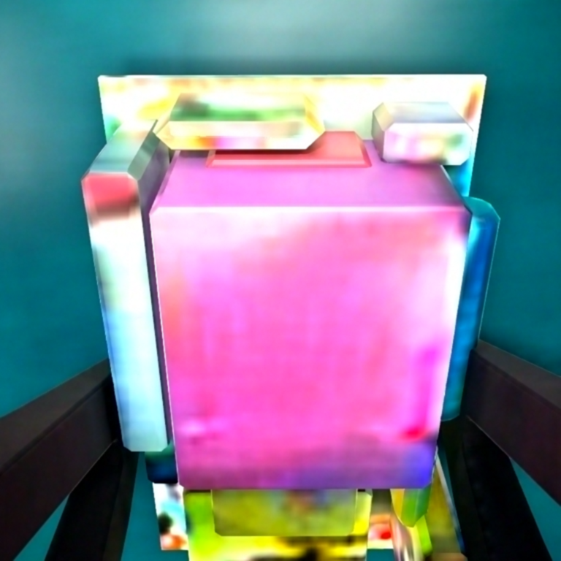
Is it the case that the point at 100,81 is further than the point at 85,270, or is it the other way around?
the point at 85,270

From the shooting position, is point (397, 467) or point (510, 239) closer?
point (397, 467)

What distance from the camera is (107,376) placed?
8.8 cm

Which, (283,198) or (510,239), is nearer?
(283,198)

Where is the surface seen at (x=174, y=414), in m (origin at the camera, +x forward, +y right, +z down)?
(0.081, -0.013, 0.017)

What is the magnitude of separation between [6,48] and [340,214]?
0.202 feet

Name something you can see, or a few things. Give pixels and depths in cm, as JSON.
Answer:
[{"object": "circuit board", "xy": [227, 193], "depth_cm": 7.0}]

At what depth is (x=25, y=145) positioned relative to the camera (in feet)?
0.341

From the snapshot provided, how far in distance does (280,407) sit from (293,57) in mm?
52

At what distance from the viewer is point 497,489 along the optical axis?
3.53 inches

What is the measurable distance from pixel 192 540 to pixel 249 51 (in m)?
0.076

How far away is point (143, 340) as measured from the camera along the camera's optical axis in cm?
7.9

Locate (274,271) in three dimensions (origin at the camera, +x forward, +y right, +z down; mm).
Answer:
(71, -1, -1)

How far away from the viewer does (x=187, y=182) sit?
0.241 feet

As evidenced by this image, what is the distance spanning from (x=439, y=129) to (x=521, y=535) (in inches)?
2.10

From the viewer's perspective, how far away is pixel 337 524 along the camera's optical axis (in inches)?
3.88

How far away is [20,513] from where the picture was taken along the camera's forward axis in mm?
61

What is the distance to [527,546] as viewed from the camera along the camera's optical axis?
0.278 ft
